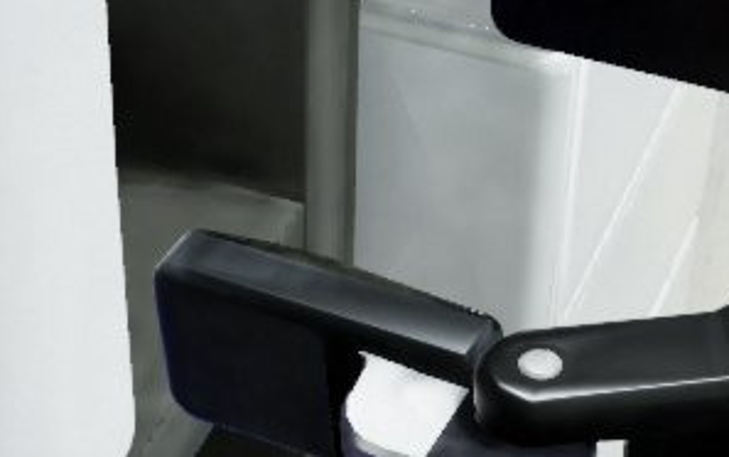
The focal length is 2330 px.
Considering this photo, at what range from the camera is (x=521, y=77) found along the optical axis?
416 mm

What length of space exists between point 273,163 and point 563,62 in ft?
0.178

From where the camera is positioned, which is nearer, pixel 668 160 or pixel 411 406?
pixel 411 406

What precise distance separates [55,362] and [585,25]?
8.8 cm

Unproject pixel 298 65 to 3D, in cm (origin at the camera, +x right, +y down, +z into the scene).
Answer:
(-1.1, -2.8, 40.0)

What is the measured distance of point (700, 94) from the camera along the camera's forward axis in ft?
1.838

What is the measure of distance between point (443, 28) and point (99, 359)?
109 millimetres

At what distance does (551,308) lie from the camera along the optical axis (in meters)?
0.452

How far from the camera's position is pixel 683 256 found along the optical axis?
1.987 ft

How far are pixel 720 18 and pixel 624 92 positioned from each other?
178 mm

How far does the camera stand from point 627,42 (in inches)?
11.63

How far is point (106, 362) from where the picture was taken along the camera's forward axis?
0.343m

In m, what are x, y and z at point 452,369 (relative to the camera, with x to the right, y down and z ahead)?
(0.009, 0.014, 0.224)

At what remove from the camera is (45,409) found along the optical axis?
325mm

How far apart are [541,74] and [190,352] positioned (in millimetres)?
183

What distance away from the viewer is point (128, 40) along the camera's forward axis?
1.348 ft

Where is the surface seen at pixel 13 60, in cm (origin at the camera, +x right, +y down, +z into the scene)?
(-4.3, -2.1, 28.8)

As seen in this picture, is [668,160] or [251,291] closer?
[251,291]

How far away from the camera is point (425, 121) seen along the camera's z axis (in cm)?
43.0

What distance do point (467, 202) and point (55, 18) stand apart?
156 millimetres
